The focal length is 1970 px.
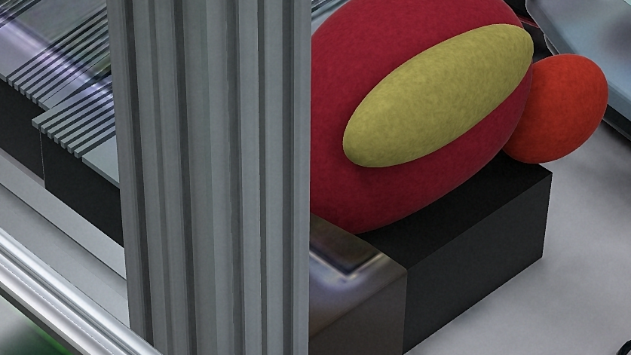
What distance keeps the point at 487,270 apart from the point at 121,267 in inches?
8.40

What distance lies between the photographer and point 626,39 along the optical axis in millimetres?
1215

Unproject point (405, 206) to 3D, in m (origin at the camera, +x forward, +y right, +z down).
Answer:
(1.051, 0.048, 0.015)

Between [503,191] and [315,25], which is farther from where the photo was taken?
[315,25]

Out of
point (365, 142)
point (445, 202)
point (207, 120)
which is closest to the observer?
point (207, 120)

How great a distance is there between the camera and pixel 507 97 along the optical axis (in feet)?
3.457

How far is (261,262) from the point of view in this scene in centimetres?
80.2

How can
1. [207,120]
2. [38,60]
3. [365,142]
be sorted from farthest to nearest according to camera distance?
[38,60]
[365,142]
[207,120]

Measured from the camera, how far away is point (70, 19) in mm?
1205

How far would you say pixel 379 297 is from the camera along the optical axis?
0.986m

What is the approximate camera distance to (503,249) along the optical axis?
111.3 centimetres

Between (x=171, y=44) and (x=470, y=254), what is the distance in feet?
1.320

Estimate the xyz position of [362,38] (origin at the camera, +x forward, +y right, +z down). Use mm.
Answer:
(1030, 25, -73)

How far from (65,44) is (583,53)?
31.5cm

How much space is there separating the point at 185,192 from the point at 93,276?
0.879 feet

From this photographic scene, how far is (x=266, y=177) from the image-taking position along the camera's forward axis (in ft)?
2.537

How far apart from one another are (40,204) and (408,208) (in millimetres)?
200

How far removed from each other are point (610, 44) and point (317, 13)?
0.181 m

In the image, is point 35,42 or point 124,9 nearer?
point 124,9

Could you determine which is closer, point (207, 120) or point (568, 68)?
point (207, 120)

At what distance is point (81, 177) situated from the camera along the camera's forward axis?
1126mm

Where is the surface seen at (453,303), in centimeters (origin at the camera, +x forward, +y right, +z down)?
(110.1, 7.7, 7.0)

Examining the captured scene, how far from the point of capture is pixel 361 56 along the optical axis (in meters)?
1.025
